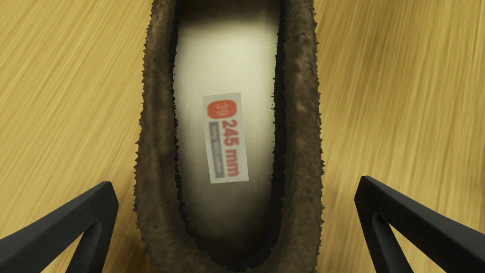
Query: Find which of the surface at (406, 60) and the surface at (390, 171) is closer to the robot's fingertips.
Result: the surface at (390, 171)
Query: if the hand moves 20 centimetres straight ahead, does it still fall short of the surface at (40, 117)
Result: no
Query: Which way, and how far, should the hand shift sideways to be centered on the surface at (40, 117) (centimetres)? Round it. Write numbers in words.
Result: twelve centimetres to the left
